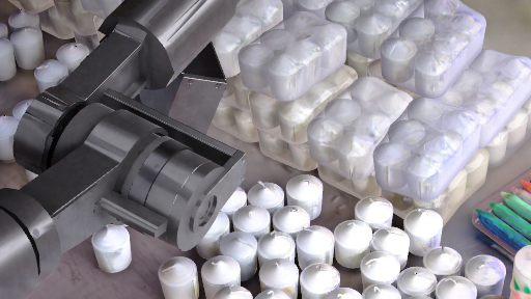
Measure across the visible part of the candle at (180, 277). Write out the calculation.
Actual span ~ 3.8 cm
Edges: (158, 277), (198, 277)
Span in the image = 198 - 158 = 40 px
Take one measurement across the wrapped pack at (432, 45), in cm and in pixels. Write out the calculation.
Actual span ~ 11.4 cm
Edges: (398, 86), (466, 6)
Span in the image = sqrt((466 - 398)**2 + (86 - 6)**2) = 105 px
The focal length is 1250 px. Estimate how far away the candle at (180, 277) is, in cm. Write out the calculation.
Depth = focal length * actual span / span in the image = 1250 * 3.8 / 40 = 118.8 cm
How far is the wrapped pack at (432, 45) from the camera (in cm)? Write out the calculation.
Depth = focal length * actual span / span in the image = 1250 * 11.4 / 105 = 135.7 cm
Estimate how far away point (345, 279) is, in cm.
124.9
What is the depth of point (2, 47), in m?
1.492
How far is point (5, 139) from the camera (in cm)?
138.4
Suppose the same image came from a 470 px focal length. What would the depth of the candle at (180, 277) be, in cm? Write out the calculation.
Depth = focal length * actual span / span in the image = 470 * 3.8 / 40 = 44.6 cm
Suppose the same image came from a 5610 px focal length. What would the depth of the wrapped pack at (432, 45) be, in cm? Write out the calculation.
Depth = focal length * actual span / span in the image = 5610 * 11.4 / 105 = 609.1 cm
